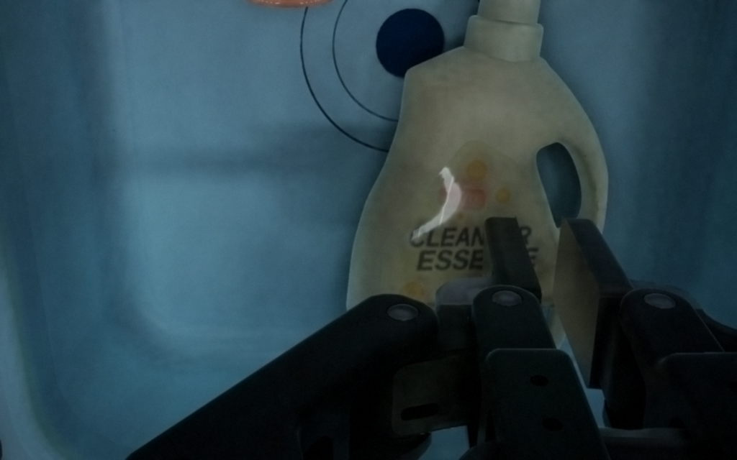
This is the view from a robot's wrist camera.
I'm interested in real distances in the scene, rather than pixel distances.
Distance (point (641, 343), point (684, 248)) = 10.2 cm.
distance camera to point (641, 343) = 11.3 cm.
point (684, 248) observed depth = 20.3 cm.
